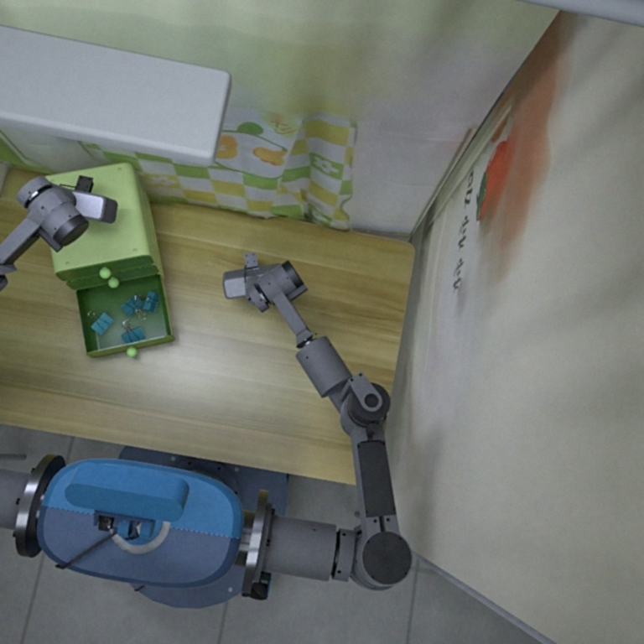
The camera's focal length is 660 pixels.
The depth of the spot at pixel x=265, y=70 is 997 millimeters.
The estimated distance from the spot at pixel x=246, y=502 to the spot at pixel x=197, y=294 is 696 millimeters.
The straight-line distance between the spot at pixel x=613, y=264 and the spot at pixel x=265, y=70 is 594 millimeters.
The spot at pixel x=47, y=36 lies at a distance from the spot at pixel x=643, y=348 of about 609 millimeters.
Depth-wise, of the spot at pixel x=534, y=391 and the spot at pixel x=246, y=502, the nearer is the spot at pixel x=534, y=391.
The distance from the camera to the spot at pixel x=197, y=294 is 1557 millimeters.
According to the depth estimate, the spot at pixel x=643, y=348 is 592 millimeters from the camera.
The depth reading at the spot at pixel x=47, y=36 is 599 millimeters.
